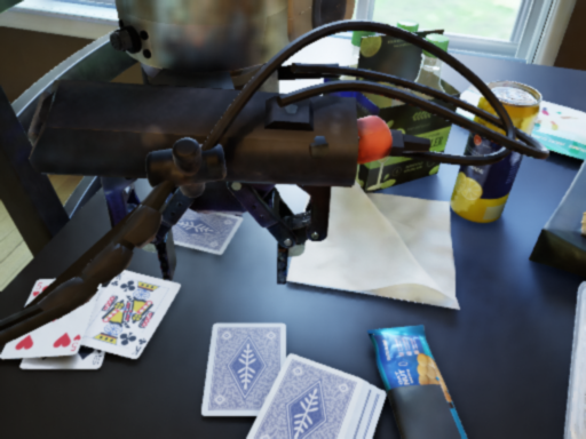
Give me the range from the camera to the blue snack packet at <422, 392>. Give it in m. 0.396
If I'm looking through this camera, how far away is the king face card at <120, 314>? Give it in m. 0.456
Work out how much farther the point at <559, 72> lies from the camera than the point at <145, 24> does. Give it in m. 0.685
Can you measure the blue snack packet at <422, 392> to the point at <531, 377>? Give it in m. 0.100
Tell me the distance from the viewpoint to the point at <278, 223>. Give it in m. 0.339
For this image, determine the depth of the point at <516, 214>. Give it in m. 0.596
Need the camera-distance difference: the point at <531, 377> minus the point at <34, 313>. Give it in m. 0.254
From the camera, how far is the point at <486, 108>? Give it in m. 0.506
